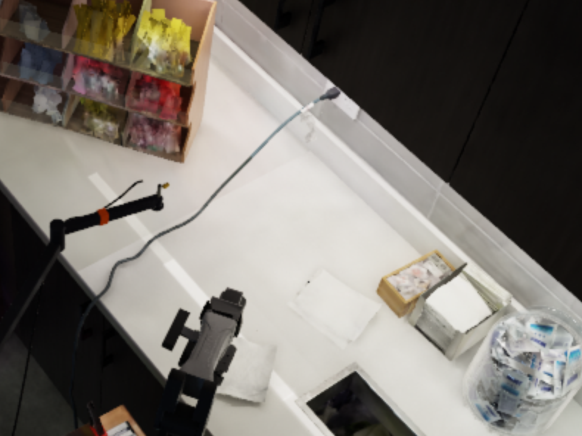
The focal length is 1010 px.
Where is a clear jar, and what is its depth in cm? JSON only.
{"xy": [514, 385], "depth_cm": 209.8}
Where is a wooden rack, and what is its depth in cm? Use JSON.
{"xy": [56, 44], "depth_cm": 249.3}
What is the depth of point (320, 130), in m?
2.653
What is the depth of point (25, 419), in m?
3.138
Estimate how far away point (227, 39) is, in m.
2.846
